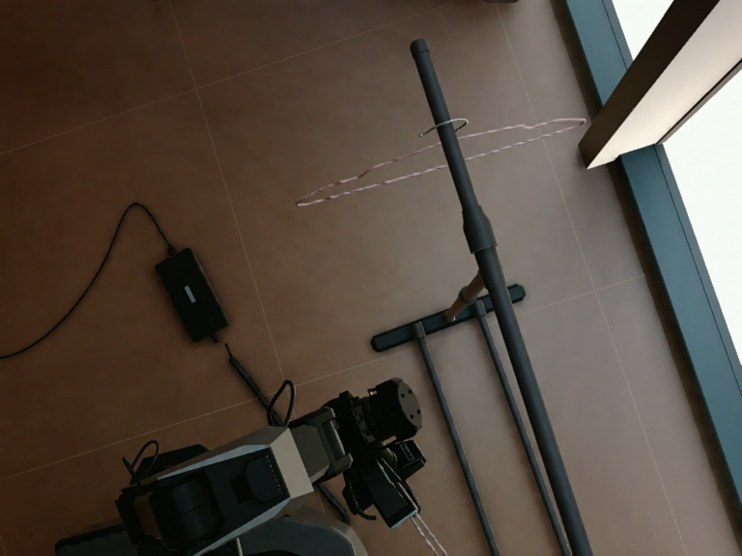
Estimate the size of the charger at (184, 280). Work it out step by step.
True span: about 25.6 cm
Opposite edges: (168, 248), (216, 342)
Apparent span = sqrt((216 - 168)^2 + (342 - 248)^2) = 106 px
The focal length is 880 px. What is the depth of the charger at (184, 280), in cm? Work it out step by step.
Depth = focal length * true span / apparent span = 880 * 25.6 / 106 = 212.5 cm
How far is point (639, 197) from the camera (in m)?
2.010
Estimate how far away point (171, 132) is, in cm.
216.9
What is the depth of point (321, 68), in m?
2.157
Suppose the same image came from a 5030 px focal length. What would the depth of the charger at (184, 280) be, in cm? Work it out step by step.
Depth = focal length * true span / apparent span = 5030 * 25.6 / 106 = 1214.8 cm
